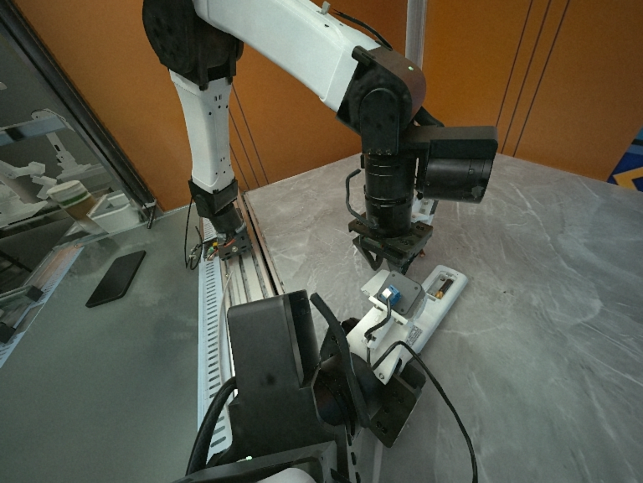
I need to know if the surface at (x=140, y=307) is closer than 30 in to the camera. Yes
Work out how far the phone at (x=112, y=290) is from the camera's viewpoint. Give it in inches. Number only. 19.5
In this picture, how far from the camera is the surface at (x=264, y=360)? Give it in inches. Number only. 5.4
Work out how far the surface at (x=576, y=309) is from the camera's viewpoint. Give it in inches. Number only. 12.0
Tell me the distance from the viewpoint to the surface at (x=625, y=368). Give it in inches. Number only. 9.8
